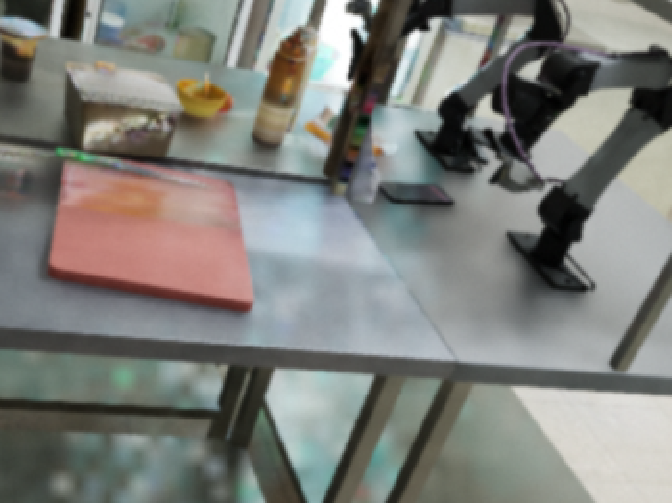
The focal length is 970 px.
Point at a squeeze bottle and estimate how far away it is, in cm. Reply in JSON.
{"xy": [275, 106], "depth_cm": 204.1}
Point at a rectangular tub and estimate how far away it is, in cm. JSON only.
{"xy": [87, 131], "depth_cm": 184.2}
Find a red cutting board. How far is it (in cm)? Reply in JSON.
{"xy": [106, 237], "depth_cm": 159.7}
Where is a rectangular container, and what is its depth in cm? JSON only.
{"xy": [123, 87], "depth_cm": 189.5}
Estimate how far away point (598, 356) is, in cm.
171.3
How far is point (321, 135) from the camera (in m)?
2.231
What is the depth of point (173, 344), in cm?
143.7
